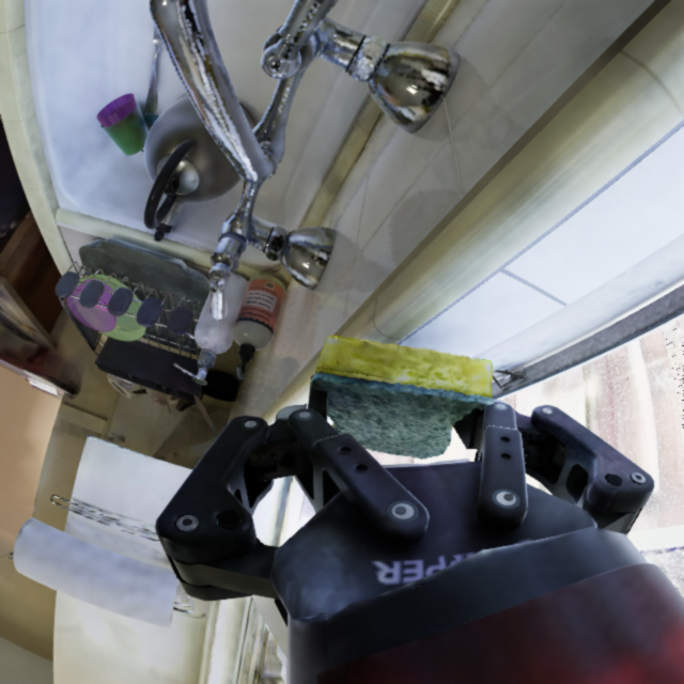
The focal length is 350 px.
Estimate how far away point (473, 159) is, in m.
0.112
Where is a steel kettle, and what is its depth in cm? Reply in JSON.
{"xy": [179, 119], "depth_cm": 40.0}
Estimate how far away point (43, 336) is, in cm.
116.0
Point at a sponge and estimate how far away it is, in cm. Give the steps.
Location: (389, 412)
Opposite edges: (310, 386), (472, 411)
Apparent size = √((472 − 310)² + (411 − 386)²) = 164 px
Actual size ≈ 6.7 cm
Distance = focal length × actual size ÷ apparent size = 350 × 6.7 ÷ 164 = 14.3 cm
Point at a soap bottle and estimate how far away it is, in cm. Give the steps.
Location: (257, 295)
Opposite edges: (240, 306), (277, 317)
Apparent size = √((277 − 240)² + (317 − 306)²) = 39 px
Actual size ≈ 6.6 cm
Distance = focal length × actual size ÷ apparent size = 350 × 6.6 ÷ 39 = 59.2 cm
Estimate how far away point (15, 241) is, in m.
0.859
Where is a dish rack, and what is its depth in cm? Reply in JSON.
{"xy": [159, 276], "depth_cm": 60.8}
